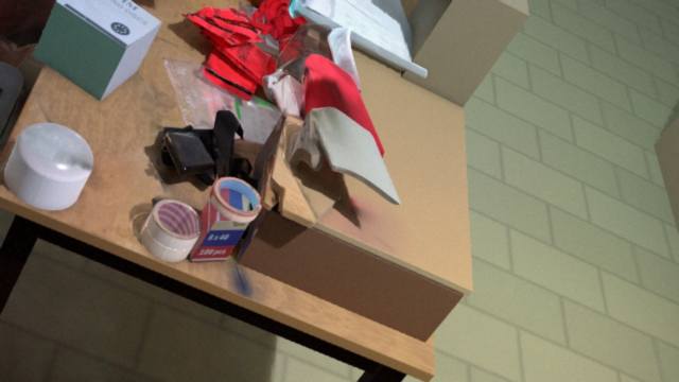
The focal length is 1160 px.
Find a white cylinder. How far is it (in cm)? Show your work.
Pixel: (52, 178)
Endpoints: (29, 204), (67, 128)
Size in pixels = sqrt((67 - 29)^2 + (204 - 128)^2) = 85 px
Physical size: about 14.4 cm
Depth = focal length * physical size / size in pixels = 1160 * 14.4 / 85 = 196.5 cm
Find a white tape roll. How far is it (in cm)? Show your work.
Pixel: (171, 241)
Endpoints: (156, 256), (186, 203)
Size in pixels = sqrt((186 - 156)^2 + (256 - 203)^2) = 61 px
Physical size: about 10.8 cm
Depth = focal length * physical size / size in pixels = 1160 * 10.8 / 61 = 205.4 cm
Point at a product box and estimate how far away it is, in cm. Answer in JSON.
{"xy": [88, 49], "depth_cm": 217.1}
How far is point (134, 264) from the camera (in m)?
2.049
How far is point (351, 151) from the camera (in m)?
2.018
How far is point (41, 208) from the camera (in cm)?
193.7
